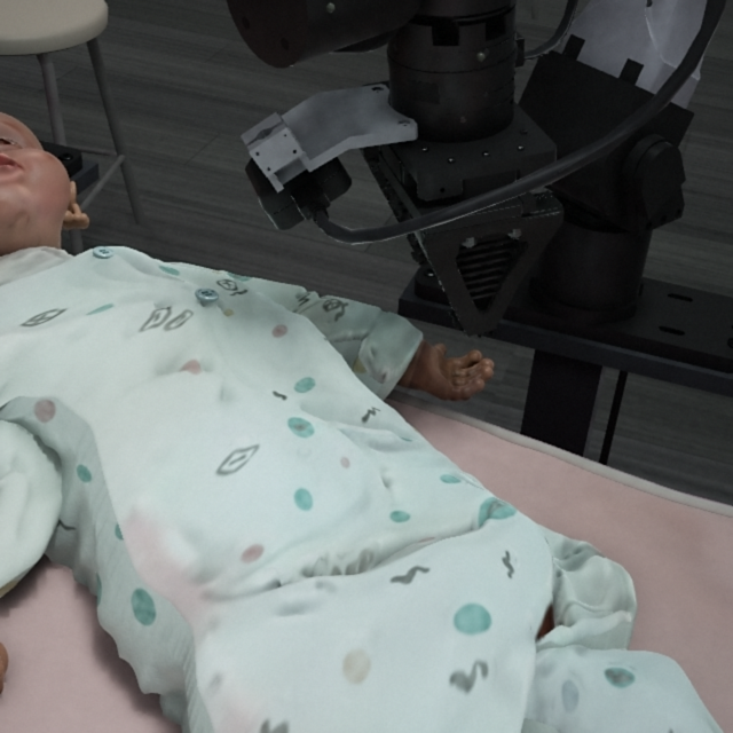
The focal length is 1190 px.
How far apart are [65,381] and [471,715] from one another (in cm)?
22.9

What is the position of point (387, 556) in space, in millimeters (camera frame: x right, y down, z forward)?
(8, 76, 477)

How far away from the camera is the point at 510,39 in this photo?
0.518m

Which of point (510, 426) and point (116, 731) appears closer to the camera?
point (116, 731)

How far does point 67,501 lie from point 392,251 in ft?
5.974

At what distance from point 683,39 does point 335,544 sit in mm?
326

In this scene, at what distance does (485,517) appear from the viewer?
493 millimetres

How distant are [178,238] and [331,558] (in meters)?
1.869

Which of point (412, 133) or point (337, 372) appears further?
point (337, 372)

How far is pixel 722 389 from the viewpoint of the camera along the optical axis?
67.8 cm

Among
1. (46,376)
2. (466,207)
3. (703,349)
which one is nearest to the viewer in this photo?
(466,207)

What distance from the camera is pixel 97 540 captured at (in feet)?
1.556

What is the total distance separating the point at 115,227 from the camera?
229.3cm

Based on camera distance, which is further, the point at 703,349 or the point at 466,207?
the point at 703,349

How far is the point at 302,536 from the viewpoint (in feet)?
1.533

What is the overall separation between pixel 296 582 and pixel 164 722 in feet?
0.249

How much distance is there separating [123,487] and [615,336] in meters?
0.327

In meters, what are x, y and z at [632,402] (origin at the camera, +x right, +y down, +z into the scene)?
(0.435, 0.059, 1.942)

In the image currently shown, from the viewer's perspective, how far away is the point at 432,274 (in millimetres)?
723

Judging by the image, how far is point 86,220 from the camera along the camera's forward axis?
655mm

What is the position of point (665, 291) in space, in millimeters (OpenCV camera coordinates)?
(183, -46, 728)

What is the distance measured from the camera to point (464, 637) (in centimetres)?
42.4

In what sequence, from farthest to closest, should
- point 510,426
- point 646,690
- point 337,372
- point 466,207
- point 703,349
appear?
point 510,426
point 703,349
point 337,372
point 466,207
point 646,690
